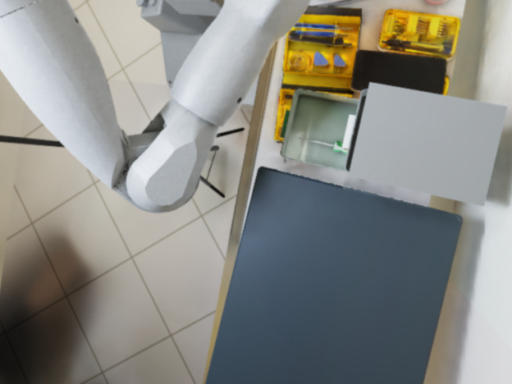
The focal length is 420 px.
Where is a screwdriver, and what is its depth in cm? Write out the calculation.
Location: (441, 48)
Opposite edges: (381, 42), (450, 50)
Apparent size = √((450 - 381)² + (50 - 42)²) = 69 px
True size ≈ 12.9 cm
Depth = focal length × true size / apparent size = 420 × 12.9 / 69 = 78.5 cm
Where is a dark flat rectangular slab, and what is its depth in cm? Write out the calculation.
Location: (354, 294)
Opposite edges: (227, 292), (433, 343)
Apparent size = √((433 - 227)² + (343 - 292)²) = 212 px
True size ≈ 34.7 cm
Depth = focal length × true size / apparent size = 420 × 34.7 / 212 = 68.7 cm
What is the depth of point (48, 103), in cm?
52.4
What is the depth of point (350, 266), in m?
0.704
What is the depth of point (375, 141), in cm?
60.9
